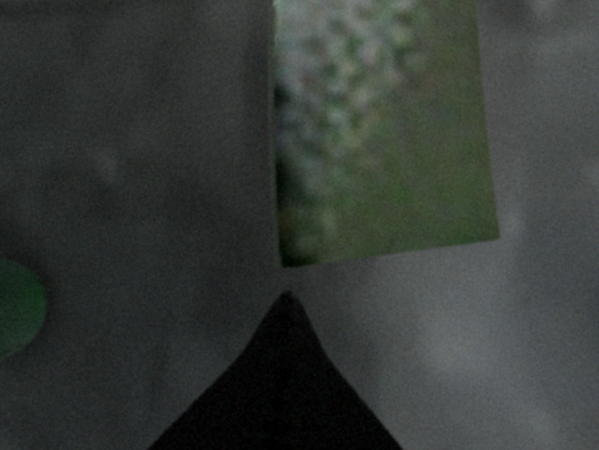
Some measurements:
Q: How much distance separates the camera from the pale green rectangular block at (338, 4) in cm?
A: 8.1
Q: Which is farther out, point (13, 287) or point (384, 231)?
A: point (13, 287)
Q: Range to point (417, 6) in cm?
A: 8.1
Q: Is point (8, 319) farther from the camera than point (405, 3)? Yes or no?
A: yes
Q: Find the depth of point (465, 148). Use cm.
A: 8.4
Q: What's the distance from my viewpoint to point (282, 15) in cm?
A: 8.2
